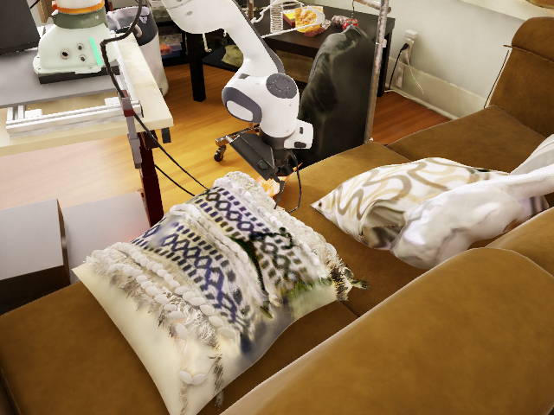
Say the depth of the white cloth at pixel (455, 231).
1. 95.9 cm
2. 178.3 cm
Answer: 1
Say the depth of the wavy patterned pillow at pixel (352, 205).
1. 122.3 cm
2. 31.0 cm
3. 61.6 cm
4. 15.6 cm
Answer: 1
Say the depth of the surface at (220, 394).
1. 96.4 cm
2. 255.4 cm
3. 59.2 cm
4. 156.9 cm
Answer: 1
